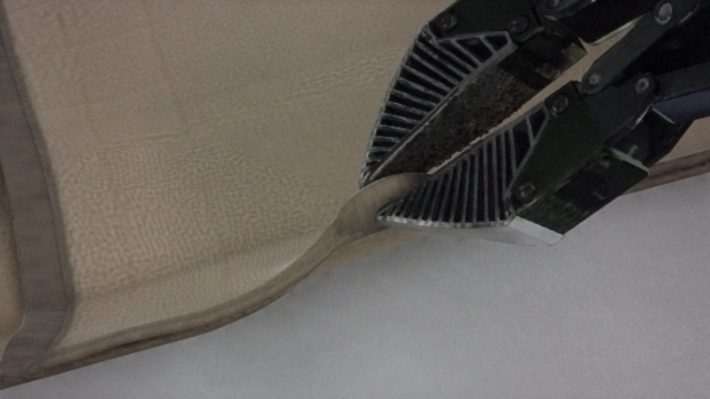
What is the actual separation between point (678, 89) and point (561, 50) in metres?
0.049

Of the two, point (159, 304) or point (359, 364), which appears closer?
point (159, 304)

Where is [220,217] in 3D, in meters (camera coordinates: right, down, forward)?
(-0.049, 0.007, 0.574)

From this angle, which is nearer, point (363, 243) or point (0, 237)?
point (363, 243)

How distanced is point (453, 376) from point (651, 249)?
0.090 metres

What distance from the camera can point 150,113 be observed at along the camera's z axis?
0.614 m

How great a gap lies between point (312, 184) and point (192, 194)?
0.148 feet

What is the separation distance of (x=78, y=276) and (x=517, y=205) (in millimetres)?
197

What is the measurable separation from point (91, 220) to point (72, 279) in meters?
0.027

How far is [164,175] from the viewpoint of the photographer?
0.592 m

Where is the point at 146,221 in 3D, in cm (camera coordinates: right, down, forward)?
(-7.6, 0.8, 57.7)

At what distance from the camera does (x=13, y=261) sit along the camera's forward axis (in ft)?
1.901

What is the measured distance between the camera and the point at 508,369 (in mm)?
562

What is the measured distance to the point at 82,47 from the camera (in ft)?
2.075

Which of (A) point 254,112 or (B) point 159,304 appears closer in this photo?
(B) point 159,304

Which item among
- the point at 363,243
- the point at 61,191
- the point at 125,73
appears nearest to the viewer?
the point at 363,243

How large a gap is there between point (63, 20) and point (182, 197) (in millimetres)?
107

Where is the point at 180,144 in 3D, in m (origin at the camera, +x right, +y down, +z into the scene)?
(-0.067, -0.021, 0.603)

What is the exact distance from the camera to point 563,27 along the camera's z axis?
45.7cm

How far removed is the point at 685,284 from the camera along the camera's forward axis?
575 mm

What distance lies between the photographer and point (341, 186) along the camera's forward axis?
22.71 inches

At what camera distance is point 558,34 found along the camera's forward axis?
1.468 feet

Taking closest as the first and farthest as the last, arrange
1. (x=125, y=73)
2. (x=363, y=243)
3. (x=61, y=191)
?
(x=363, y=243)
(x=61, y=191)
(x=125, y=73)
